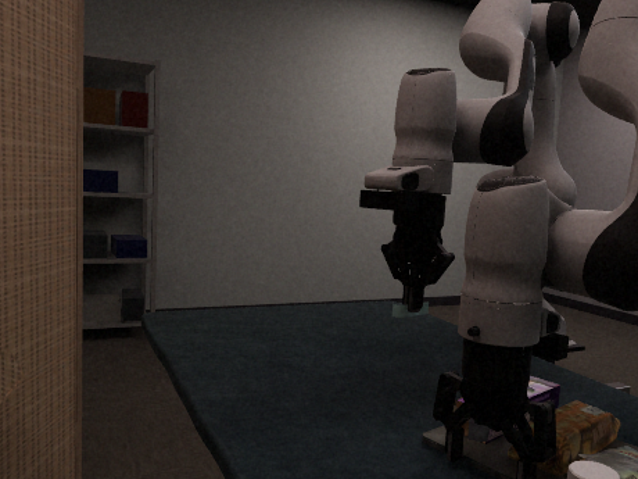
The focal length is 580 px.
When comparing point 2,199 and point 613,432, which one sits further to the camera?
point 2,199

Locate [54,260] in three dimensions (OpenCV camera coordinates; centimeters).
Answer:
(-70.7, 5.6, 159.8)

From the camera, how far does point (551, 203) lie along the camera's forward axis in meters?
0.621

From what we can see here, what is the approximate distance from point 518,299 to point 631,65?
0.281 metres

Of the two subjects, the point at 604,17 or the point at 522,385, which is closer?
the point at 522,385

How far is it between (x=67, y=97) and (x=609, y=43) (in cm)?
143.5

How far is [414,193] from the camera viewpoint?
2.498ft

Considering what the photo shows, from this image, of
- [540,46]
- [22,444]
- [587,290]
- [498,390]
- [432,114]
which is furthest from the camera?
[22,444]

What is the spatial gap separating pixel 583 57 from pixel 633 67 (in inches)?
2.96

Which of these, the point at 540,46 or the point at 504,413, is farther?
the point at 540,46

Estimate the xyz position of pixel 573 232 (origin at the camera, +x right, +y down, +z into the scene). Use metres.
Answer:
(0.268, -0.007, 0.594)

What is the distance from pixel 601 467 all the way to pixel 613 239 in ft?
0.852

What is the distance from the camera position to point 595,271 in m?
0.558

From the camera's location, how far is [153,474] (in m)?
2.118

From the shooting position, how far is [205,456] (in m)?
2.268

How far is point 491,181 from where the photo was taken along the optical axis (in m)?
0.615

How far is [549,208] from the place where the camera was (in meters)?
0.620

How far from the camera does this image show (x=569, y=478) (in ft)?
1.155

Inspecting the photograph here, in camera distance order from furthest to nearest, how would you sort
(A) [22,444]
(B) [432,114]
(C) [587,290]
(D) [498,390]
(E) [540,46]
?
(A) [22,444]
(E) [540,46]
(B) [432,114]
(D) [498,390]
(C) [587,290]

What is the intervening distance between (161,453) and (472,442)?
72.68 inches

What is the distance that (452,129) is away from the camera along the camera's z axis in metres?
0.801

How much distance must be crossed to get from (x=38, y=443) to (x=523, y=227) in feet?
4.766

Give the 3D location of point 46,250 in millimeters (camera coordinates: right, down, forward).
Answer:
(-709, 29, 1554)
